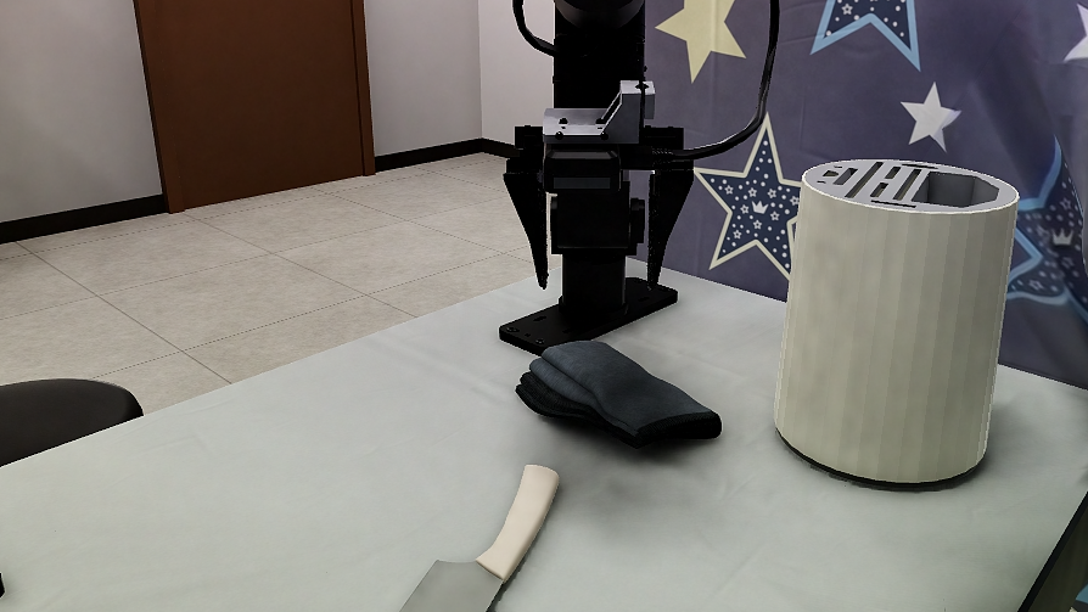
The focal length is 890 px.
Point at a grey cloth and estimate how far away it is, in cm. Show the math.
Position in the image: (606, 391)
Edge pixels: (530, 363), (721, 431)
Size in the image = sqrt((721 - 530)**2 + (431 - 363)**2) = 203 px
Actual size ~ 17.0 cm
Distance from the camera = focal length * actual size / size in the image = 890 * 17.0 / 203 = 74.5 cm
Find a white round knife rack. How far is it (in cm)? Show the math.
Position in the image: (897, 366)
Edge pixels: (873, 485), (913, 162)
Size in the image = sqrt((913 - 873)**2 + (485 - 162)**2) = 325 px
Actual size ~ 23.5 cm
Distance from the camera = focal length * actual size / size in the image = 890 * 23.5 / 325 = 64.4 cm
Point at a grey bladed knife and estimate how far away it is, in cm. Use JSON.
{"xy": [478, 593], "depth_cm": 50.1}
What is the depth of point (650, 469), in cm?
63.7
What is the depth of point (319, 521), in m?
0.570
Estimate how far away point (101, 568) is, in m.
0.522
